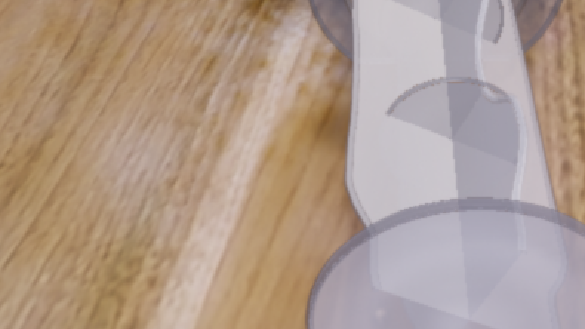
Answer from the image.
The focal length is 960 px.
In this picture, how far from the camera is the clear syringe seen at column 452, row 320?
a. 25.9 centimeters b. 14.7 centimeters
b
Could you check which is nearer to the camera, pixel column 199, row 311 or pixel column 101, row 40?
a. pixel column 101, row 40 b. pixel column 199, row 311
b
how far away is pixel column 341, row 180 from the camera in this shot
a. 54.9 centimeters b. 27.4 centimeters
b
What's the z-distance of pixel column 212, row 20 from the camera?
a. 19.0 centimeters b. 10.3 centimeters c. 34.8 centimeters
c
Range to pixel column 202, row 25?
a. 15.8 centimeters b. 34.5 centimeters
b
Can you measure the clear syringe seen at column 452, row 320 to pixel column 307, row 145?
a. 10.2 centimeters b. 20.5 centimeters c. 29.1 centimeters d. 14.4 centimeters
d
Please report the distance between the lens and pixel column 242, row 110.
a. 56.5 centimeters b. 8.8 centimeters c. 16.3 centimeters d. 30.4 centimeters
d
